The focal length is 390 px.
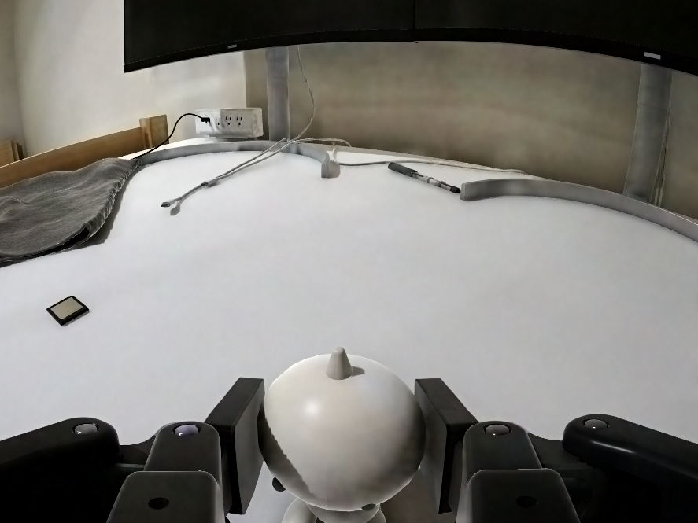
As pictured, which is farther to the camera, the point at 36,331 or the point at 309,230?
the point at 309,230

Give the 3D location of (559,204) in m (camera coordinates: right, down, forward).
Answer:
(0.266, -0.073, 0.441)

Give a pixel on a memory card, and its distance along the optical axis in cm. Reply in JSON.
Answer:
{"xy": [66, 314], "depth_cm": 21.5}

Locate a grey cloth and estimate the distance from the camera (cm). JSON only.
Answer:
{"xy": [62, 212], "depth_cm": 39.9}

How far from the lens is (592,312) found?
228mm

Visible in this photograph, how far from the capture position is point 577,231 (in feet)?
1.183

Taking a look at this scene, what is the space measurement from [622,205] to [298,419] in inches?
20.62

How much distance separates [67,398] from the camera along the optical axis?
0.154 meters

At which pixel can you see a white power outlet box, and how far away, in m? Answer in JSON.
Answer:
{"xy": [220, 127], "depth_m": 0.859}

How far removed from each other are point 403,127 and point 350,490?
2.295 ft

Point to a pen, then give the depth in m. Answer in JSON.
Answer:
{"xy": [427, 180], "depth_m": 0.495}

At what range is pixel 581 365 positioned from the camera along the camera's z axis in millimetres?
182

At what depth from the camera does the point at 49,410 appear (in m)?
0.145

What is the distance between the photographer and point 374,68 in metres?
0.677

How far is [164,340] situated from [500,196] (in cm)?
41.1

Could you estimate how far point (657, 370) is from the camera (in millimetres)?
172

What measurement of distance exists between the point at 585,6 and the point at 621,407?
404mm

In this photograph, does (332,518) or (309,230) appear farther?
(309,230)

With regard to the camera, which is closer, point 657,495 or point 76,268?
point 657,495

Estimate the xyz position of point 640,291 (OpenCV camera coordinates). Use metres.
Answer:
(0.233, 0.021, 0.251)

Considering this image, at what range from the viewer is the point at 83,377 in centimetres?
16.9
